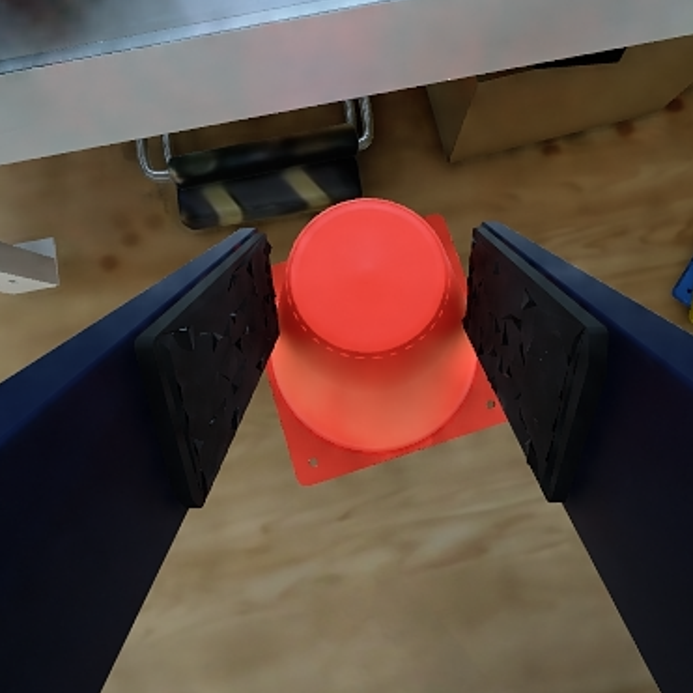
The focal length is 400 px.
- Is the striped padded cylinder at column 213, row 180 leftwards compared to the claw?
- Yes.
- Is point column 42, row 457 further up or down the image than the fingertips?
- Down.
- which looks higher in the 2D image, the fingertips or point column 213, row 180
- Point column 213, row 180.
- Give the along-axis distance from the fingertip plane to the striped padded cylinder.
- About 31.5 cm.
